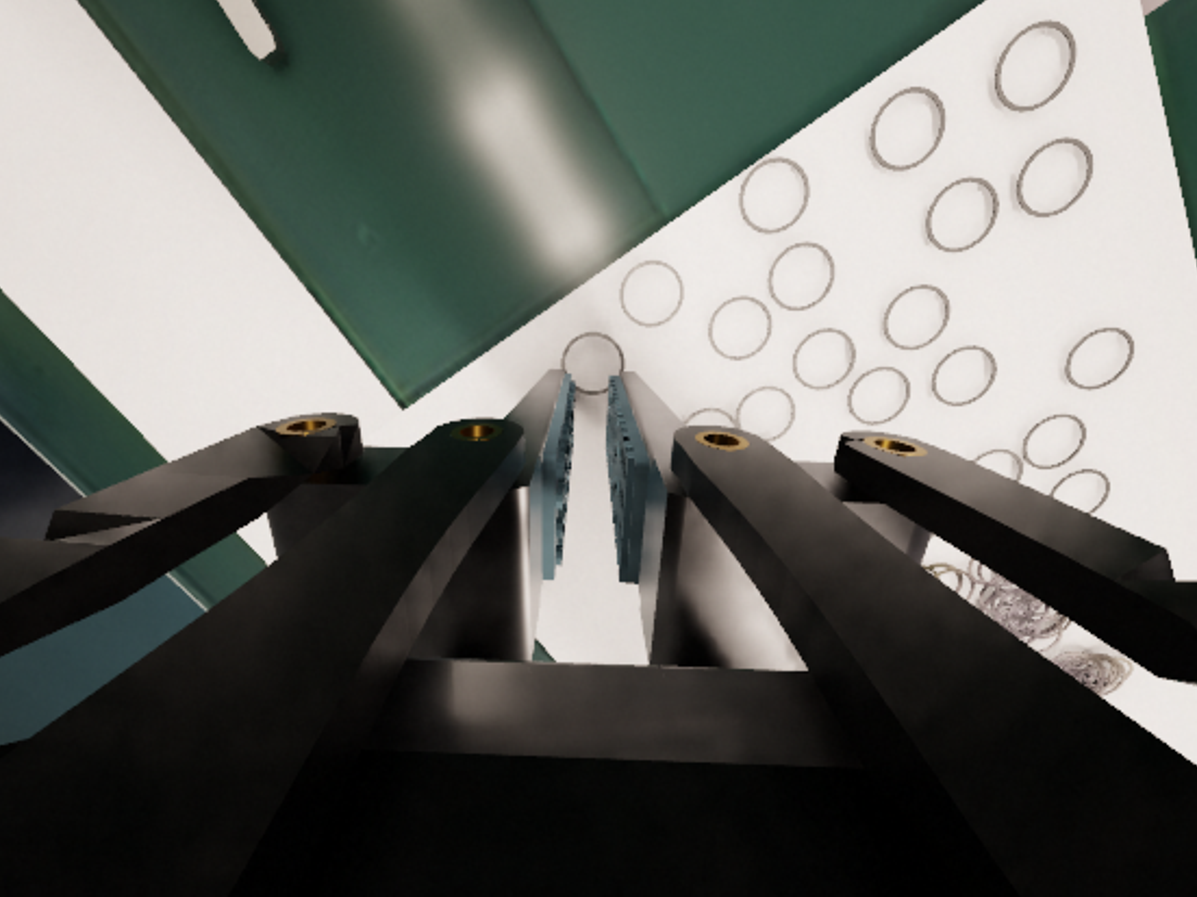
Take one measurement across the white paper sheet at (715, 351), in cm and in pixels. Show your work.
Physical span ≈ 23.0 cm
Edges: (387, 422), (1192, 249)
Span in the image = √((1192 - 387)² + (422 - 249)²) = 823 px
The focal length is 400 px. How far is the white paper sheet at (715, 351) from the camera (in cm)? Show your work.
Depth = focal length · physical span / span in the image = 400 · 23.0 / 823 = 11.2 cm
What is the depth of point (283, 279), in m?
0.115
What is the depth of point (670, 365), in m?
0.120
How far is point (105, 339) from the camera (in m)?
0.122
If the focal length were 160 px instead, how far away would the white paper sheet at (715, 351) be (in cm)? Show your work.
Depth = focal length · physical span / span in the image = 160 · 23.0 / 823 = 4.5 cm
